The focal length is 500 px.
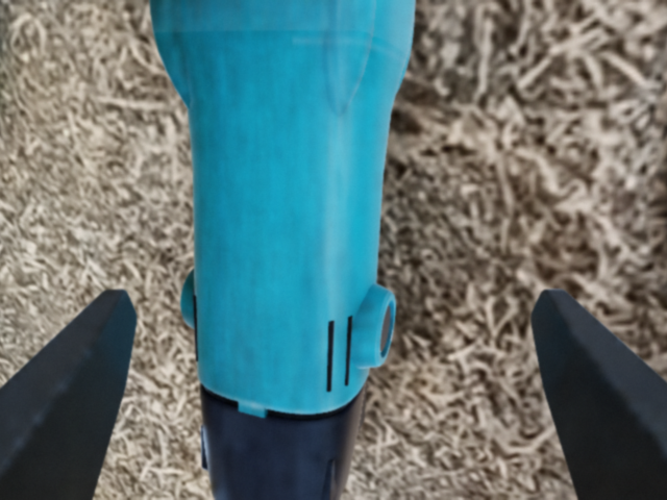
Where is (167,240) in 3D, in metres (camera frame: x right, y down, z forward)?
(-0.075, -0.004, 0.222)

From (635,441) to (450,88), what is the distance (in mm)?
125

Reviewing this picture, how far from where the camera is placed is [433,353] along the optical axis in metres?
0.20

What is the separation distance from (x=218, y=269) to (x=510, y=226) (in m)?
0.10

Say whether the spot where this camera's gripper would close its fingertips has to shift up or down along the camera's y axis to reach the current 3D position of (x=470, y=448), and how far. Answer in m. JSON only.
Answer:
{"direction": "down", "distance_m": 0.069}

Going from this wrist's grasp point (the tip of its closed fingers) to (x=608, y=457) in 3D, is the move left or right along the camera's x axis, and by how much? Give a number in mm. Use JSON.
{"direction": "right", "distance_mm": 46}

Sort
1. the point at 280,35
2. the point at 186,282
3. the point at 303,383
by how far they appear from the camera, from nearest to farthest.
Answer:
the point at 280,35 → the point at 303,383 → the point at 186,282

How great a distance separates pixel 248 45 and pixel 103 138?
0.387 ft

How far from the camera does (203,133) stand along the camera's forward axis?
0.431 feet

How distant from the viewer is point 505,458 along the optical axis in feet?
0.66

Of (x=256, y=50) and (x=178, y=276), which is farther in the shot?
(x=178, y=276)

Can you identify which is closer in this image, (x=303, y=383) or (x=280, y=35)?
(x=280, y=35)

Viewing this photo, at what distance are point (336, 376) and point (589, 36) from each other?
12.6 cm

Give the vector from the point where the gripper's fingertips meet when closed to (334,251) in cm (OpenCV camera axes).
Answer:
(0.0, -1.1, 2.5)

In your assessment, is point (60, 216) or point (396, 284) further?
point (60, 216)

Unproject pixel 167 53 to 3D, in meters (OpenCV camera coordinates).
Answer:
(-0.043, -0.050, 0.127)

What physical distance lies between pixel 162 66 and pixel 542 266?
0.525 ft

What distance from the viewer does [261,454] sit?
0.500ft

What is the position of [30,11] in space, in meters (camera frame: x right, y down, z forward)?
(-0.120, -0.094, 0.195)

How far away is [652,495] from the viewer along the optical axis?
0.07m

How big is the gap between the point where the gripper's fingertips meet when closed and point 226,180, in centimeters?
4.7

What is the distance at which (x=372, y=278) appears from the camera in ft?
0.50

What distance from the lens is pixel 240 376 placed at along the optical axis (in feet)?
0.48

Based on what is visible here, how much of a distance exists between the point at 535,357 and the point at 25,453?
163mm

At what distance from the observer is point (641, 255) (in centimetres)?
16.5

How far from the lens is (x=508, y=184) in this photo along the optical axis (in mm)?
171

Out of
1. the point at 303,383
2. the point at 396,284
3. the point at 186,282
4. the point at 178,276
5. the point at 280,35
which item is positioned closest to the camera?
the point at 280,35
